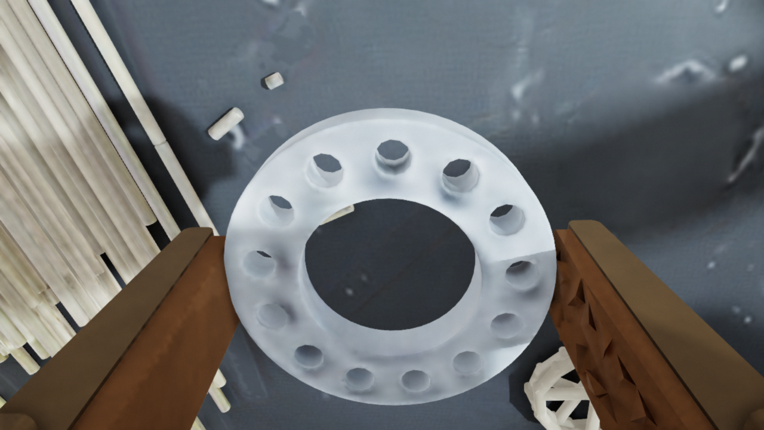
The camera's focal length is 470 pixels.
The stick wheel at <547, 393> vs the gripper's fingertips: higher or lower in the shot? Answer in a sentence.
The stick wheel at <547, 393> is lower in the shot.
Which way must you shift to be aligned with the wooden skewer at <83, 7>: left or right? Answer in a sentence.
In this image, the wooden skewer at <83, 7> sits on the gripper's left.
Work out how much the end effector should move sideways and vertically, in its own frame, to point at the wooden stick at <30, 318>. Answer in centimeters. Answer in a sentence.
The in-plane displacement from the gripper axis to the wooden stick at <30, 318> amounts to 14.6 centimeters left and 8.5 centimeters down.
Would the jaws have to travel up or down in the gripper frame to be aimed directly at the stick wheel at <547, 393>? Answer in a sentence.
To aim directly at the stick wheel at <547, 393>, the end effector must shift, in its own frame, down.
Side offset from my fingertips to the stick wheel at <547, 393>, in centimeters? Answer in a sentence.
Measured sideways from the fingers, the position of the stick wheel at <547, 393> is 6.9 centimeters right.
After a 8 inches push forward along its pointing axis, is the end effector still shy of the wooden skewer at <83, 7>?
no
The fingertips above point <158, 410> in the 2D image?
Yes.
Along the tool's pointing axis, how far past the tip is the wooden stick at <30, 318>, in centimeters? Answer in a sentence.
In the pointing direction, the distance still to close between the jaws and the wooden stick at <30, 318> is 9.4 centimeters.
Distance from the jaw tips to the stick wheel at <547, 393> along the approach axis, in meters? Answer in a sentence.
Ignoring sideways offset, the stick wheel at <547, 393> is ahead of the fingertips along the gripper's axis by 0.095 meters.
